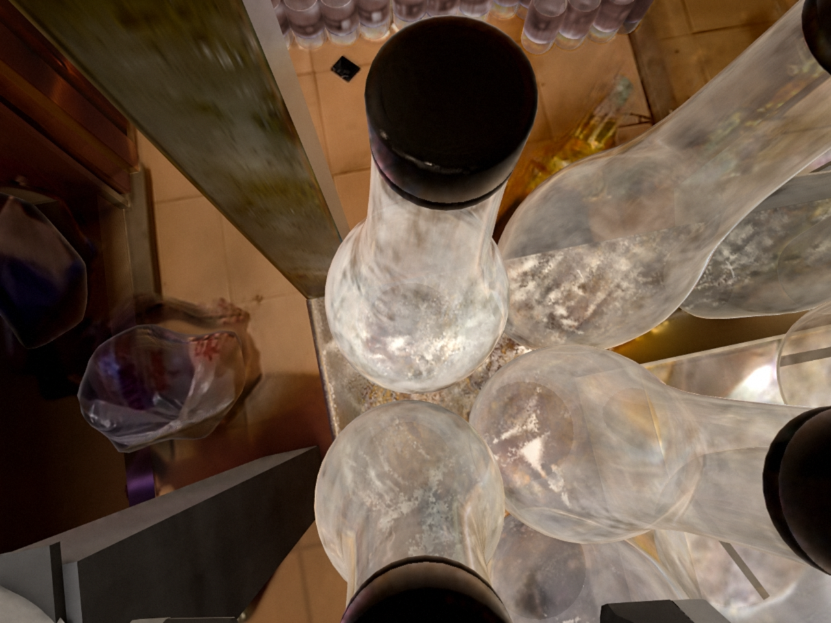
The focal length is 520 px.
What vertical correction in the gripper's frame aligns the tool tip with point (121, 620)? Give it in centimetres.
In the gripper's own frame, the vertical correction needed to align with point (121, 620) is 16.3 centimetres down.

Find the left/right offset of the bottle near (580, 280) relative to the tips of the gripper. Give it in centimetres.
For the bottle near (580, 280): 6.9 centimetres to the right.

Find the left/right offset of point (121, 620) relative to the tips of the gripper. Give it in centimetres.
For point (121, 620): 21.3 centimetres to the left.

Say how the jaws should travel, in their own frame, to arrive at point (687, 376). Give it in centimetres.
The TCP reaches point (687, 376) after a tool-frame translation of 14.1 centimetres to the right, 2.6 centimetres up and 18.5 centimetres forward.

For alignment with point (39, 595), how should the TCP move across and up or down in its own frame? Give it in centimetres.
Aligning the claw with point (39, 595) in the end effector's frame takes 23.8 centimetres to the left and 12.0 centimetres down.

